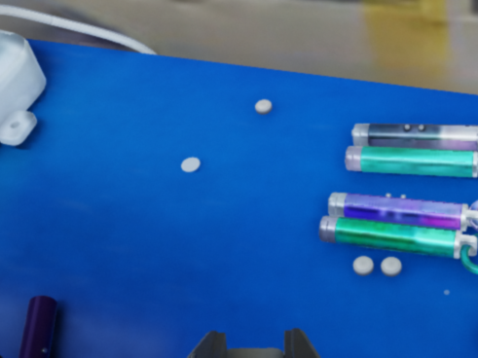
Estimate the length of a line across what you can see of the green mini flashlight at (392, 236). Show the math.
Physical size ≈ 7.2 cm
Edge pixels: (319, 228), (477, 246)
Size in pixels = √((477 − 319)² + (246 − 228)²) = 159 px
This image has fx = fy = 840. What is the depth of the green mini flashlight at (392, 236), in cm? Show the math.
Distance from the camera = focal length × physical size ÷ size in pixels = 840 × 7.2 ÷ 159 = 38.0 cm
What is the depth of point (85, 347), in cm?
37.6
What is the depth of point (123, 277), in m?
0.400
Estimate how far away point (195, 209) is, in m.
0.423
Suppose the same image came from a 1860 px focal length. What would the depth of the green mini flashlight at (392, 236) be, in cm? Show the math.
Distance from the camera = focal length × physical size ÷ size in pixels = 1860 × 7.2 ÷ 159 = 84.2 cm
